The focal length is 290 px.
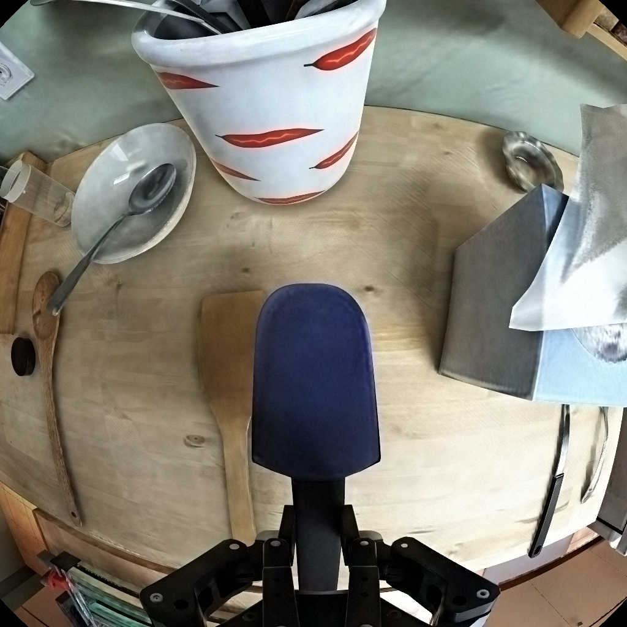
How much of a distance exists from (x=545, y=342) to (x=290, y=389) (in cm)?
13.2

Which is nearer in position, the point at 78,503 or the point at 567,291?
the point at 567,291

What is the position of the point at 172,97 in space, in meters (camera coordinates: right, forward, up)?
(-0.083, 0.125, 0.127)

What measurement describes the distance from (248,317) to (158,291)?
0.311 ft

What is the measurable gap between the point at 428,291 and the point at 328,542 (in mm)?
209

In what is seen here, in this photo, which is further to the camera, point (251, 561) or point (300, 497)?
point (300, 497)

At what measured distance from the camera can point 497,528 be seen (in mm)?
215

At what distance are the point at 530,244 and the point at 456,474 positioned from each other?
0.704ft

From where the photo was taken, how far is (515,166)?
22.3 cm

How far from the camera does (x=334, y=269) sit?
24.5 cm

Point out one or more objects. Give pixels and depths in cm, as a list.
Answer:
- clear cylindrical container [56, 197]: 21.9 cm
- blue silicone spatula [304, 407]: 15.1 cm
- wooden spoon [52, 283]: 24.5 cm
- small dish [523, 161]: 24.8 cm
- metal spoon [155, 182]: 23.9 cm

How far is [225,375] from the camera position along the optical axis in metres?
0.234

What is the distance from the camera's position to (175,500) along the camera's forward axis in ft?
0.751

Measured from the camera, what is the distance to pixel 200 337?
0.783ft

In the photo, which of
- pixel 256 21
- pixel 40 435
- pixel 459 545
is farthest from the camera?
pixel 40 435

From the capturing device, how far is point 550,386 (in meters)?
0.103

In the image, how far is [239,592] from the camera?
0.089 meters

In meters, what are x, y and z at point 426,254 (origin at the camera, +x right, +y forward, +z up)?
(0.101, 0.243, 0.053)
